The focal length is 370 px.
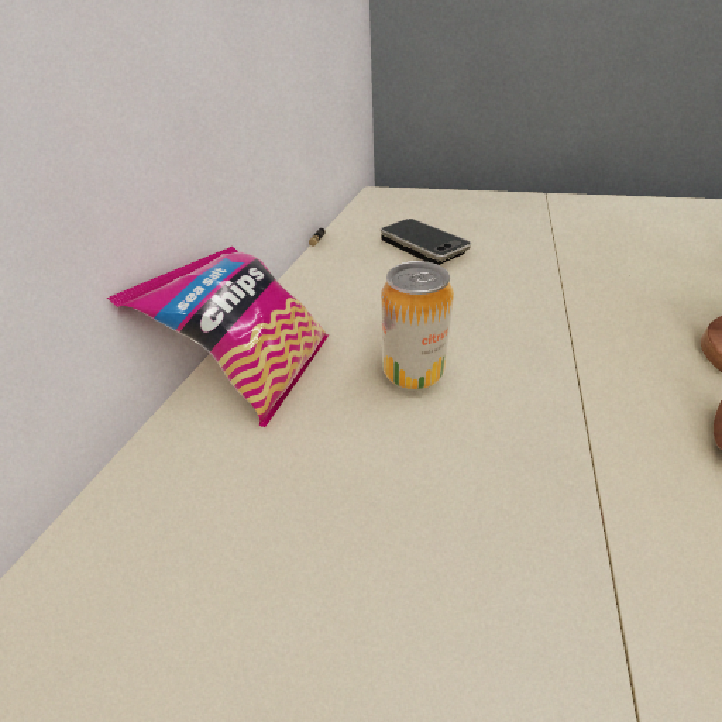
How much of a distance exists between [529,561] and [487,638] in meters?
0.057

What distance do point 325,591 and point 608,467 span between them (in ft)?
0.790

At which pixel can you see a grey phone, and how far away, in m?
(427, 234), 0.621 m

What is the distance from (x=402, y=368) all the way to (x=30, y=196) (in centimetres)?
30.4

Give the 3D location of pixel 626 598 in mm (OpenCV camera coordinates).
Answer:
(167, 149, 235)

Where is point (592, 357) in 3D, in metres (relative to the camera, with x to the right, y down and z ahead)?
(0.250, -0.004, 0.404)

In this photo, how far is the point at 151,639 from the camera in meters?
0.233

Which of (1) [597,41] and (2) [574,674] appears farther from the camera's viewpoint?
(1) [597,41]

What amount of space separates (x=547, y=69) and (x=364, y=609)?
0.965 m

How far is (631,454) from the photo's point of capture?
31.2cm

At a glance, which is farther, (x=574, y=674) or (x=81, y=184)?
(x=81, y=184)

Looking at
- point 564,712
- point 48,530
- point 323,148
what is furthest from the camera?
point 323,148

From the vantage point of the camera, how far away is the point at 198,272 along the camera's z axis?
0.344 meters

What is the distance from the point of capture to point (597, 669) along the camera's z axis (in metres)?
0.210

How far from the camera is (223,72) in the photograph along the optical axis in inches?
15.78

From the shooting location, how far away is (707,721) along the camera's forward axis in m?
0.193

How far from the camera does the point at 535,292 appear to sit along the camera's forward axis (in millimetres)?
507

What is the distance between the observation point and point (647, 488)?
0.289 metres
